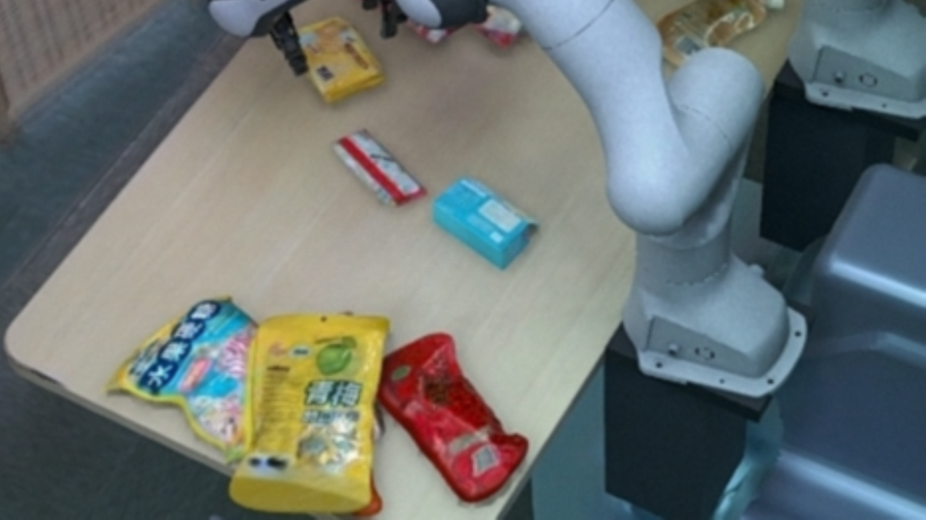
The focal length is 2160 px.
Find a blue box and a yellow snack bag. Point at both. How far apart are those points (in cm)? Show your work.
Blue box: at (463, 216), depth: about 279.8 cm
Yellow snack bag: at (313, 396), depth: about 261.9 cm
Offset in the image plane: about 28.8 cm
Depth offset = 279.8 - 261.9 = 17.9 cm
Straight-line distance = sqrt(offset in the image plane^2 + depth offset^2) = sqrt(28.8^2 + 17.9^2) = 33.9 cm
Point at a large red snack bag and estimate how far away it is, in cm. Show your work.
Pixel: (473, 432)
Edges: (415, 442), (480, 395)
Apparent span = sqrt((480 - 415)^2 + (442 - 395)^2) = 80 px
Actual span: about 9.7 cm
Depth = focal length * actual span / apparent span = 2160 * 9.7 / 80 = 261.9 cm
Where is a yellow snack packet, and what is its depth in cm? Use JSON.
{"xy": [327, 62], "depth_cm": 303.2}
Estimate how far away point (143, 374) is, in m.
2.695
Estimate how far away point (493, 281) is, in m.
2.771
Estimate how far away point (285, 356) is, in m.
2.658
